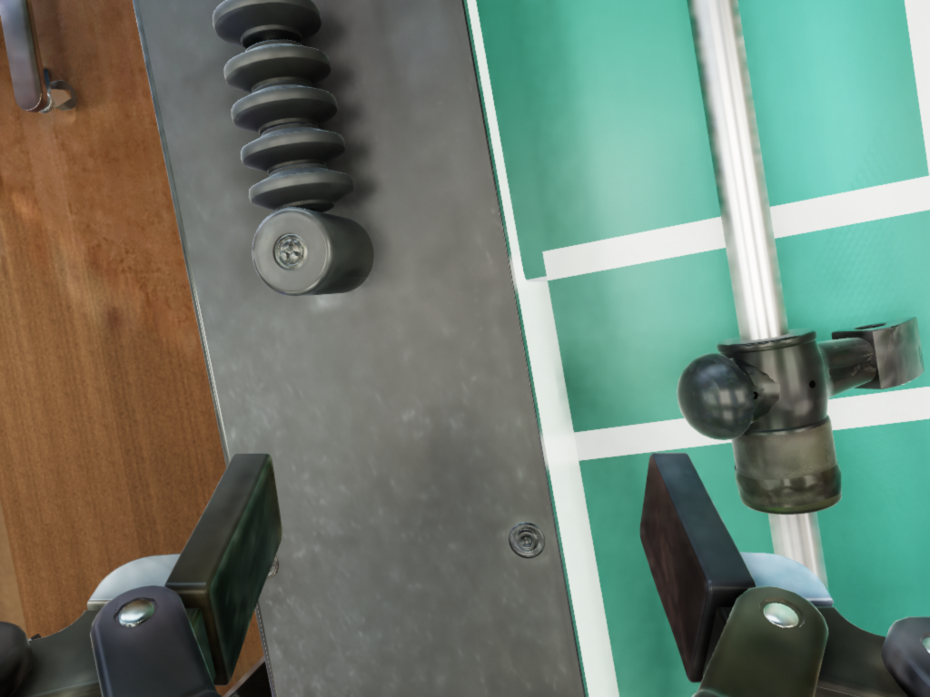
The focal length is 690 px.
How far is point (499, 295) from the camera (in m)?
0.220
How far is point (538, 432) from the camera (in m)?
0.221
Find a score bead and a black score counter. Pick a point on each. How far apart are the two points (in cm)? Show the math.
Score bead: at (298, 192), depth: about 19.9 cm
Black score counter: at (294, 234), depth: about 19.9 cm
Difference across the image: about 1.2 cm
Depth difference = 19.9 - 19.9 = 0.0 cm
Total distance = sqrt(difference across the image^2 + depth difference^2) = sqrt(1.2^2 + 0.0^2) = 1.2 cm
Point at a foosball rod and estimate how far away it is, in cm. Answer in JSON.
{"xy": [786, 387], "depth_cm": 22.4}
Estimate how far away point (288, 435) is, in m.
0.242
